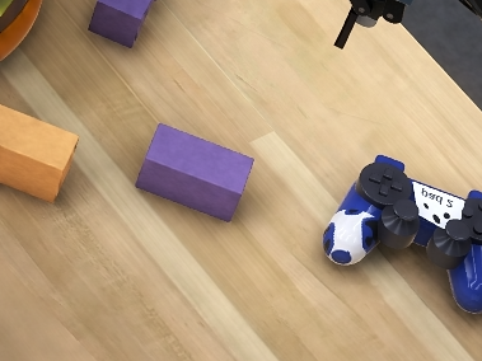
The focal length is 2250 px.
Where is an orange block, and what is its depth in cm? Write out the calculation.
Position in the image: (32, 165)
Opposite edges: (14, 187), (41, 120)
Apparent size = sqrt((41 - 14)^2 + (187 - 120)^2) = 72 px
Physical size ≈ 5.2 cm
Depth = focal length * physical size / apparent size = 2250 * 5.2 / 72 = 162.5 cm
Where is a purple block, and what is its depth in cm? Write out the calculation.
Position in the image: (179, 153)
Opposite edges: (146, 154), (242, 191)
Apparent size = sqrt((242 - 146)^2 + (191 - 154)^2) = 103 px
Physical size ≈ 7.5 cm
Depth = focal length * physical size / apparent size = 2250 * 7.5 / 103 = 163.8 cm
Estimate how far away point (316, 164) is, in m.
1.72
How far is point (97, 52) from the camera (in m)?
1.72
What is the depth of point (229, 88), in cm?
174.0
